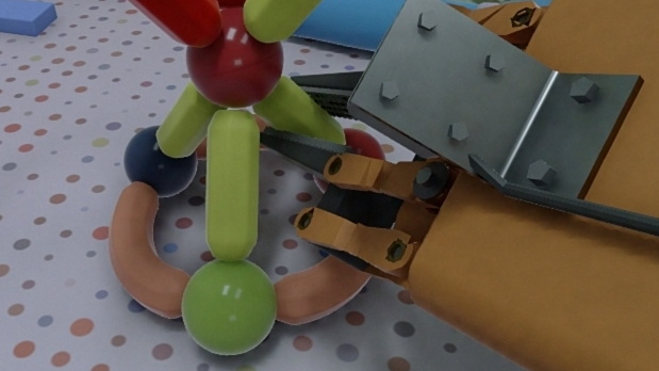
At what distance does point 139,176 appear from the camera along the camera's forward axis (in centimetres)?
25.3

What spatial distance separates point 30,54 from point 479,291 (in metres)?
0.379

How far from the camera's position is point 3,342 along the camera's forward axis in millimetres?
214

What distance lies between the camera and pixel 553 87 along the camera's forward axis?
118 millimetres

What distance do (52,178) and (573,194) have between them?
0.261 meters

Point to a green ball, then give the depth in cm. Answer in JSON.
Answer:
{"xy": [246, 315], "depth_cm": 19.1}

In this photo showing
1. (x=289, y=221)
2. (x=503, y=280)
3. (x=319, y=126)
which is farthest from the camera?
(x=289, y=221)

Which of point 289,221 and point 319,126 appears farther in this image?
point 289,221

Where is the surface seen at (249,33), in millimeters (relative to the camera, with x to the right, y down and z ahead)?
(-27, -50, 184)

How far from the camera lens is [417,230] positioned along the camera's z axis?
14.2 centimetres

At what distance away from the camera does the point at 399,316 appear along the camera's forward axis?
225mm

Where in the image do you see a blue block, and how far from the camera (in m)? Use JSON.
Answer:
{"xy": [22, 14], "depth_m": 0.401}

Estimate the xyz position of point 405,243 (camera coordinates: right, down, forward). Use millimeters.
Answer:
(18, 14, 137)

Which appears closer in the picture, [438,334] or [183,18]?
[183,18]

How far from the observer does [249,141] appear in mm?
195

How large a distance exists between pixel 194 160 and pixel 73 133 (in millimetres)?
97

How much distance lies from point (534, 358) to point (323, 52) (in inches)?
12.04

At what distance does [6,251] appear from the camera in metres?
0.248

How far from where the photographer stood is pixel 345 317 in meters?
0.224

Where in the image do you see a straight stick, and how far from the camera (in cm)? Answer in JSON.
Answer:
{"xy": [237, 199], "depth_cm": 19.5}
